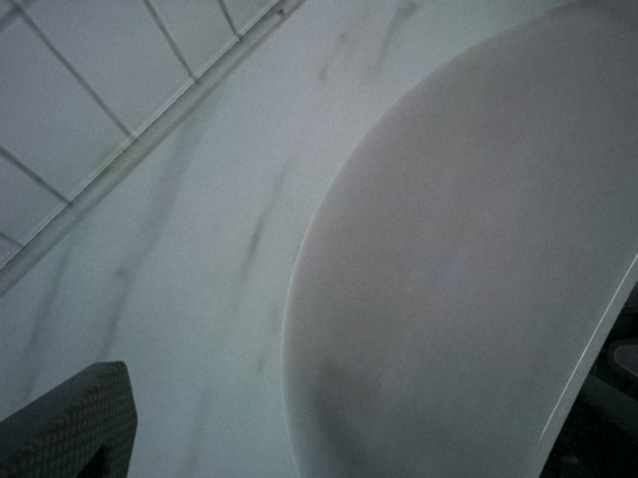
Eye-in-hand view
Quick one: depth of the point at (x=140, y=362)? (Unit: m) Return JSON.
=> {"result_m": 0.389}
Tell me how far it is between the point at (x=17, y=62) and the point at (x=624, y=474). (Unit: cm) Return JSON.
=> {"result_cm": 43.3}
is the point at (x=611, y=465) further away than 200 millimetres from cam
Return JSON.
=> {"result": false}
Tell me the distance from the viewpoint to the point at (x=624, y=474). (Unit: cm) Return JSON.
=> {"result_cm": 6.3}
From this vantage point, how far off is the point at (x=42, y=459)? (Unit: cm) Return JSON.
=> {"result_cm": 6.2}
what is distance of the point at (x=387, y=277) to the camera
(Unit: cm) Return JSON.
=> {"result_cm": 6.0}
